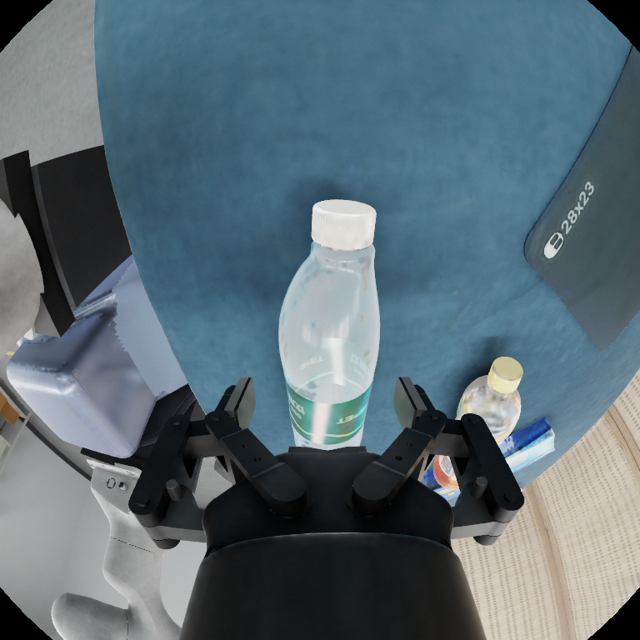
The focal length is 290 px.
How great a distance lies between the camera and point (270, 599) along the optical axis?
32 mm

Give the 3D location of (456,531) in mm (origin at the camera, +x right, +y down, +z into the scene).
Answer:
(46, 72, 71)

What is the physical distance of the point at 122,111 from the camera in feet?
0.372

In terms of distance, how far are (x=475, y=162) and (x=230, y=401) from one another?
0.195m

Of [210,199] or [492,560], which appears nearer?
[210,199]

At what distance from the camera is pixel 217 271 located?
18.6 cm

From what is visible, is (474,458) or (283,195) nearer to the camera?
(474,458)

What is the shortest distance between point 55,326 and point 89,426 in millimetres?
194

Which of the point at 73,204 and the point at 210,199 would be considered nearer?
the point at 210,199

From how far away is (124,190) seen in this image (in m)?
0.146

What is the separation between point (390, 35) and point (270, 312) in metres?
0.197

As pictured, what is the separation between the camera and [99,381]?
0.306 metres

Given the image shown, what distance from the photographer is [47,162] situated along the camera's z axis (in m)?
0.131

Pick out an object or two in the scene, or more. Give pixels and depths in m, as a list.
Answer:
- clear water bottle [327,375]: 0.155 m

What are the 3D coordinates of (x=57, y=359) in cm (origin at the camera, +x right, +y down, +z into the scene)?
(-34.4, 5.2, 26.3)

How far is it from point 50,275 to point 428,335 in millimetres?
335

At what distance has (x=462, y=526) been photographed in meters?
0.070

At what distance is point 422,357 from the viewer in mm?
236
